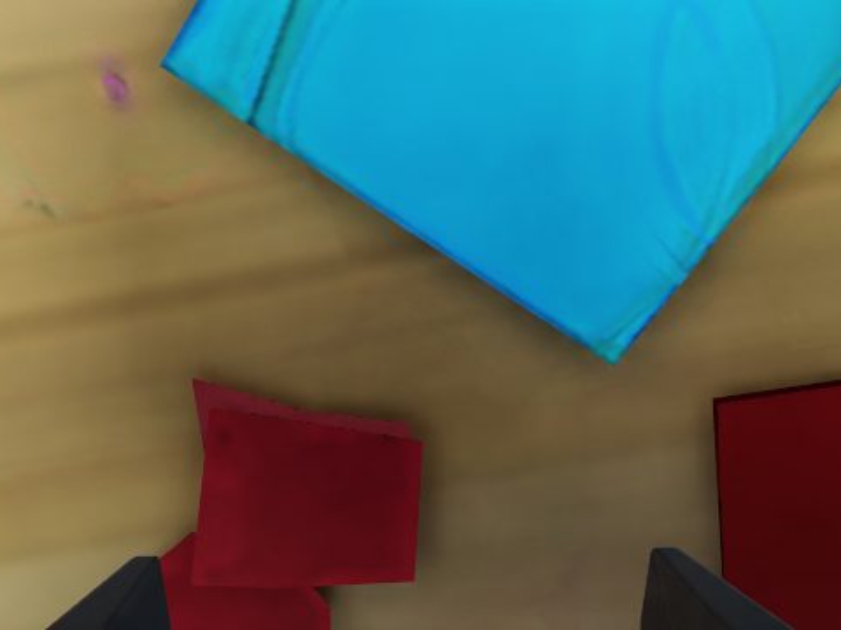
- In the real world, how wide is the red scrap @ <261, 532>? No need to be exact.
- 4 cm
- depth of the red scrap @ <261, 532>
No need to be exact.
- 16 cm
